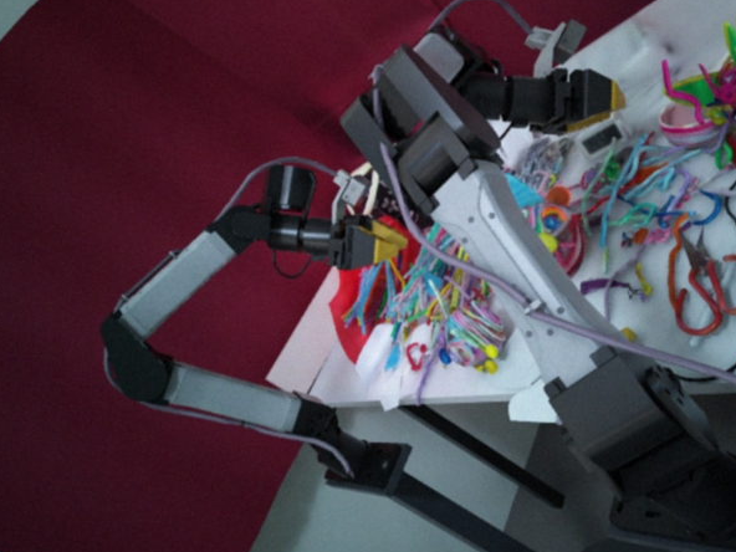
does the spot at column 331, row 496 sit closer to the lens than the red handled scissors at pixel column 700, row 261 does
nope
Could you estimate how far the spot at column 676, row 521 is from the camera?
20.5 inches
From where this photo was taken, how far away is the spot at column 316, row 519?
61.9 inches
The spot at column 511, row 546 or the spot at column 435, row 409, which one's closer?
the spot at column 511, row 546
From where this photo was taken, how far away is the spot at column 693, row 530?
19.5 inches
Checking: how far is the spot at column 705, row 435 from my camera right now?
17.7 inches
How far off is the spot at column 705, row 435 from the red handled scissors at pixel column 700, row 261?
11.2 inches
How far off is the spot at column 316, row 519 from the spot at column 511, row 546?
23.7 inches
